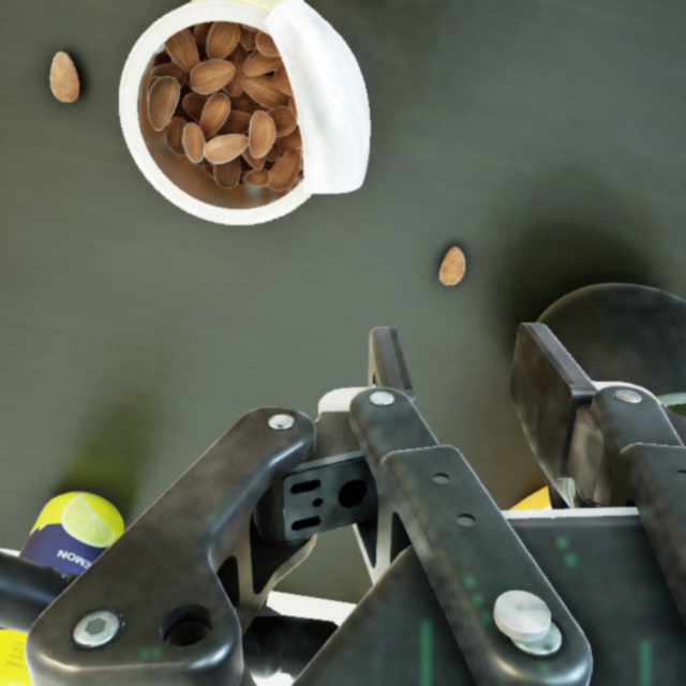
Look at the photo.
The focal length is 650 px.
In the photo, the almond can at (x=242, y=113) is found to the left of the gripper.
In the photo, pixel (x=13, y=234) is found to the left of the gripper.
In the photo, pixel (x=304, y=405) is found to the left of the gripper.
In the photo, pixel (x=1, y=282) is found to the left of the gripper.
The distance separating the almond at (x=447, y=277) from the fingertips is 18.5 cm.
From the look of it, the almond can at (x=242, y=113) is 28.0 cm from the camera.
To be level with pixel (x=304, y=405), the gripper must still advance 20.6 cm.
Pixel (x=1, y=282) lies ahead of the gripper tips, along the gripper axis, by 20.3 cm.
